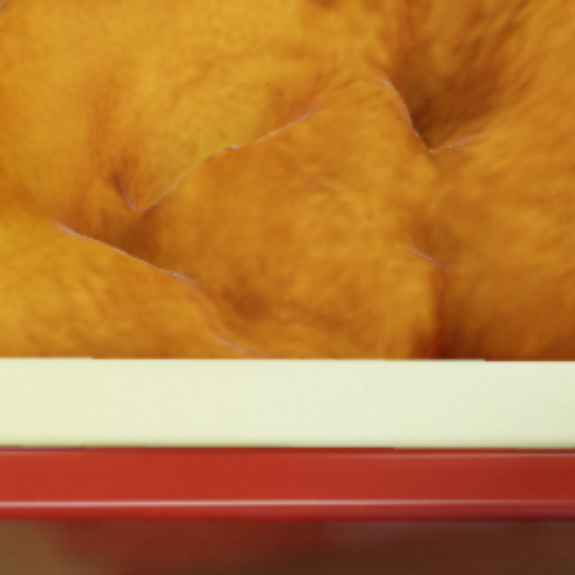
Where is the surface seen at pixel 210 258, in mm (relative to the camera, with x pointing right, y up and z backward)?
(-11, 3, -90)

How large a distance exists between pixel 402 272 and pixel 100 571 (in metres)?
0.05

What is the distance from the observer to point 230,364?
1.68 inches

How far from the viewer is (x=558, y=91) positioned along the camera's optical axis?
0.09 m

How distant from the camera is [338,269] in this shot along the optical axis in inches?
3.37

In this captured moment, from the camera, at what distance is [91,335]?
0.07 metres

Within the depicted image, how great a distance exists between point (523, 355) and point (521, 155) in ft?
0.08

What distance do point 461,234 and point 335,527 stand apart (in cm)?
5.7

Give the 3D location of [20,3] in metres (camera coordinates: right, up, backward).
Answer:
(-0.036, 0.037, -0.087)

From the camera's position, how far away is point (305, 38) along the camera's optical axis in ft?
0.35

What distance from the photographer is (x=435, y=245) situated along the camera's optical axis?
0.301 ft

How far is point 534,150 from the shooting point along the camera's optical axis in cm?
8.8

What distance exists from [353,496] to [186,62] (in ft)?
0.28

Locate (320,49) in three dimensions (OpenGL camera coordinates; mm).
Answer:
(3, 33, -104)

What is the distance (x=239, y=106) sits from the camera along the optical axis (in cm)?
11.3

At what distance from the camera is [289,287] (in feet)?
0.29
